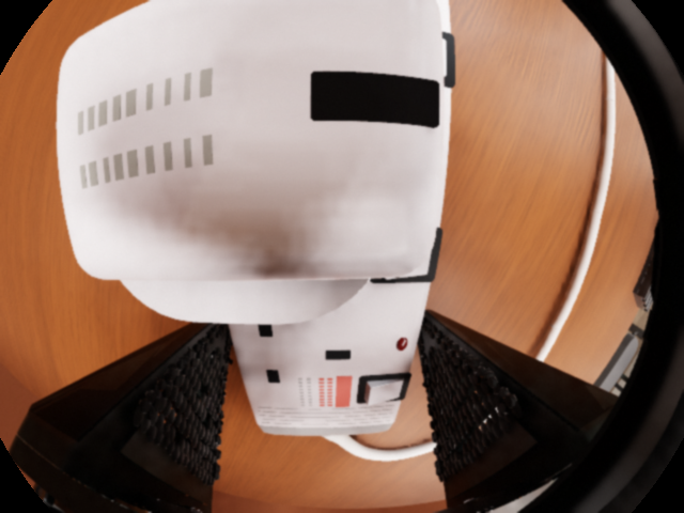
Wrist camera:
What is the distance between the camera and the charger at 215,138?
22 mm
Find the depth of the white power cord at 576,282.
127 mm
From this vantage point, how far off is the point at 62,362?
104 mm
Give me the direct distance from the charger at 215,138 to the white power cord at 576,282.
199 mm
